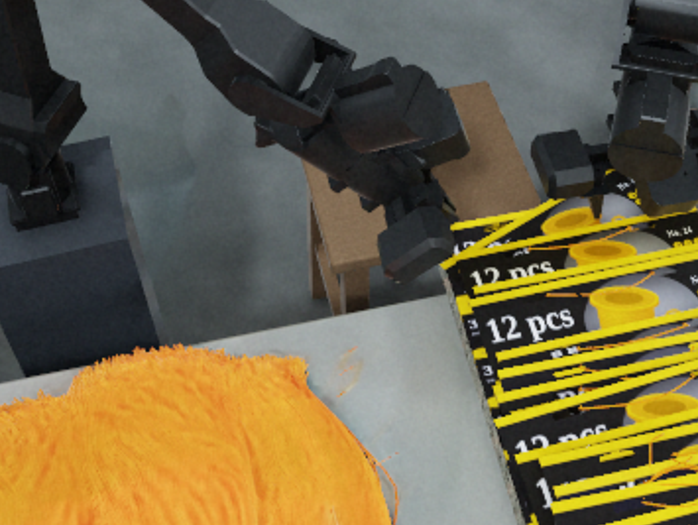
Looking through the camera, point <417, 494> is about 94.2 centimeters away.
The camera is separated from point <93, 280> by 115.4 centimeters.
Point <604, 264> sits 100.0 centimeters from the camera.
